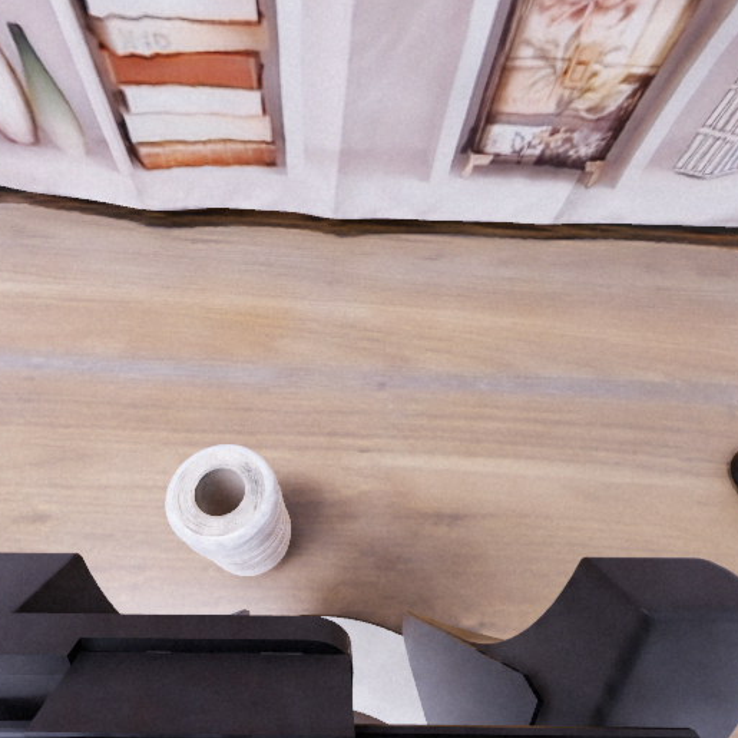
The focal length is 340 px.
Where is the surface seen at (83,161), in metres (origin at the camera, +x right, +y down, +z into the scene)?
(-0.300, -0.200, 0.359)

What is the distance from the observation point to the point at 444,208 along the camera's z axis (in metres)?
0.434

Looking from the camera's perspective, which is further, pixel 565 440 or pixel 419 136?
pixel 419 136

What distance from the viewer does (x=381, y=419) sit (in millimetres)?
285

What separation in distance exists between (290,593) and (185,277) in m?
0.330

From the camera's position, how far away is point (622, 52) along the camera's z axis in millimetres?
365

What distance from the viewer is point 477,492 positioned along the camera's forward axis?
0.841 feet

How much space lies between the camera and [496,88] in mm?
375

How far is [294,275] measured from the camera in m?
0.387

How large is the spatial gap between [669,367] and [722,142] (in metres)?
0.222

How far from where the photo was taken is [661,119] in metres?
0.408

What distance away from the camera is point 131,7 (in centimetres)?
29.7

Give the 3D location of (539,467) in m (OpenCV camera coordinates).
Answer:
(0.127, 0.088, 0.279)

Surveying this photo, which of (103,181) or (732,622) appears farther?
(103,181)

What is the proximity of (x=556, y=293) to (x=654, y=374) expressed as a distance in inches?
4.79

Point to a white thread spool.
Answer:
(238, 489)

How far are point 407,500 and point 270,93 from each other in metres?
0.368

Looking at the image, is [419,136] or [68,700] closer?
[68,700]
